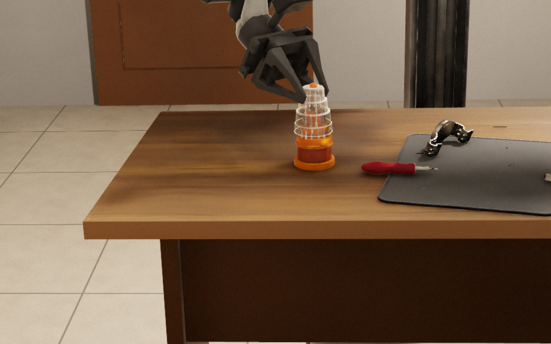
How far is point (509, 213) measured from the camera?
1.220 meters

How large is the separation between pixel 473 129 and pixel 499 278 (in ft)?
0.699

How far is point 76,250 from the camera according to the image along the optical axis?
2.897 m

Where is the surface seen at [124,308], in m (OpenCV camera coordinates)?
(-0.382, 0.348, 2.564)

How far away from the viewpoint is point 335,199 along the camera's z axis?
1.274m

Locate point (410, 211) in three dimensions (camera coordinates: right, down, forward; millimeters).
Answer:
(164, 48, 1232)

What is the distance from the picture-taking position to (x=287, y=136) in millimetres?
1506

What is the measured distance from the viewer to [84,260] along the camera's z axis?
2837 millimetres

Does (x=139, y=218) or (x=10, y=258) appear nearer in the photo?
(x=139, y=218)

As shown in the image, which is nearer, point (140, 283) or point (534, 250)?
point (534, 250)

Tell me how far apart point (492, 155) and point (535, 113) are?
21.9cm

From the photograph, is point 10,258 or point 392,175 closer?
point 392,175

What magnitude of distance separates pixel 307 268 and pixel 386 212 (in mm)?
219

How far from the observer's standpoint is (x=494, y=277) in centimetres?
140.6

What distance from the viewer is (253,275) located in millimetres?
1420

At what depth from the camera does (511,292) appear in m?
1.413

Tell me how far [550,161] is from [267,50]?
409mm
